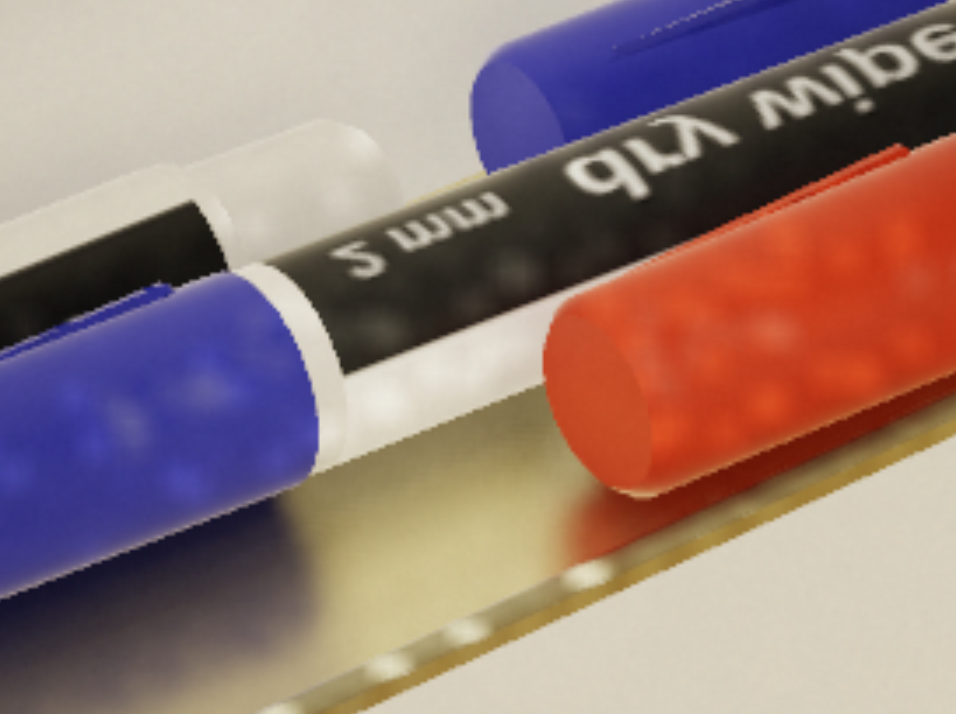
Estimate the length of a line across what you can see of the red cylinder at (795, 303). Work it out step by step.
Actual span ≈ 1.8 cm
Edges: (755, 210), (844, 416)
Span in the image = √((844 - 755)² + (416 - 210)²) = 224 px
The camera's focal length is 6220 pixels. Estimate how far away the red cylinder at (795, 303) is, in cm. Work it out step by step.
Distance = focal length · actual span / span in the image = 6220 · 1.8 / 224 = 50.0 cm
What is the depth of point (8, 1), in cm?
50.9
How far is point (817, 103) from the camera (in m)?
0.524
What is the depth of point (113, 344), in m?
0.492
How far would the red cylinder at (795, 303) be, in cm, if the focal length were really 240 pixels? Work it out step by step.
Distance = focal length · actual span / span in the image = 240 · 1.8 / 224 = 1.9 cm
